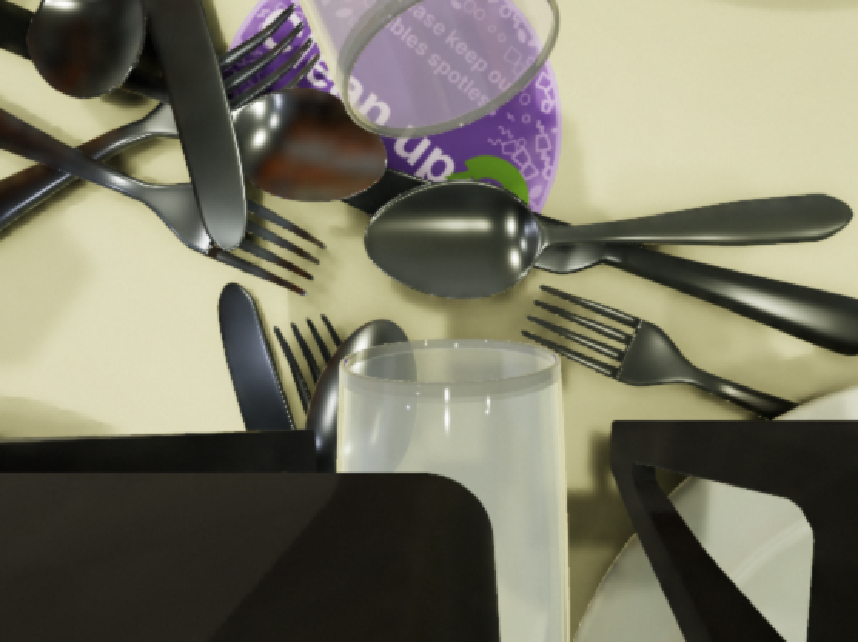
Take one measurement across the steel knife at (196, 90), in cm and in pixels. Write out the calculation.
Real size ≈ 1.9 cm
Endpoints: (168, 98), (224, 83)
Size in the image = √((224 - 168)² + (98 - 83)²) = 58 px
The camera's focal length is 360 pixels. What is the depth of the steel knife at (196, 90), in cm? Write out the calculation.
Depth = focal length · real size / size in the image = 360 · 1.9 / 58 = 11.8 cm
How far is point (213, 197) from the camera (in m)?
0.12
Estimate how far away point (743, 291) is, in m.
0.13
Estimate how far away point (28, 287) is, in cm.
13.6
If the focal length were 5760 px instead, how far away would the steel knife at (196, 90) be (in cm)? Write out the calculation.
Depth = focal length · real size / size in the image = 5760 · 1.9 / 58 = 188.7 cm
